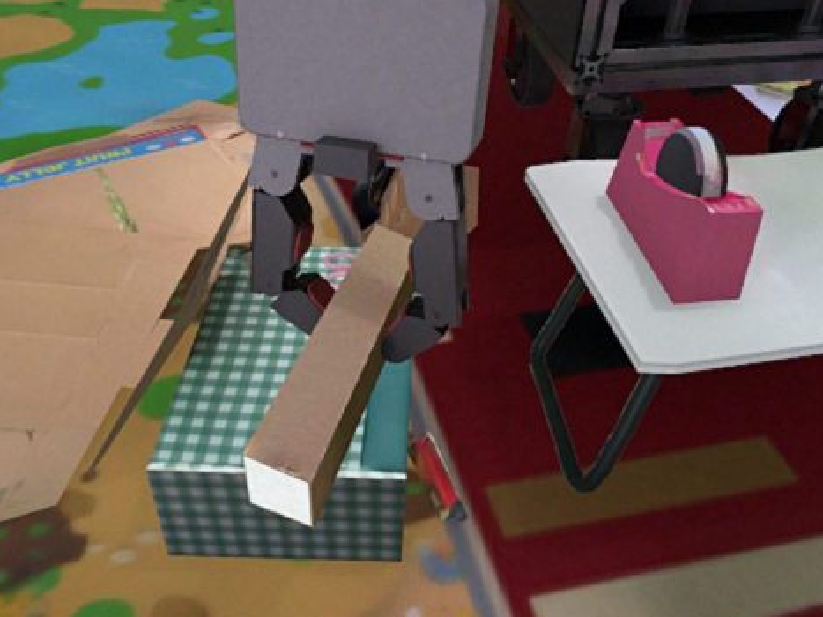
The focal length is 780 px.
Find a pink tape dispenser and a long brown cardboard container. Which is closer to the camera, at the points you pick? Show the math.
Pink tape dispenser: at (689, 177), depth ≈ 64.0 cm
Long brown cardboard container: at (296, 441), depth ≈ 54.3 cm
Comparison: 54.3 < 64.0
Answer: long brown cardboard container
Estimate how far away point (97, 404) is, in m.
0.828
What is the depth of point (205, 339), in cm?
75.7
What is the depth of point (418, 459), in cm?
79.3
